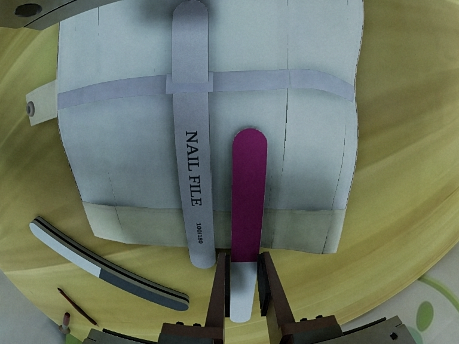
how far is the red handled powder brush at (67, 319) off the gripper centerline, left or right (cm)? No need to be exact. 29 centimeters left, approximately.
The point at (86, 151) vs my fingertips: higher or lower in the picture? In the picture, the point at (86, 151) appears higher than the fingertips.
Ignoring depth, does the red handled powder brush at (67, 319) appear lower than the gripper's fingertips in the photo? Yes.
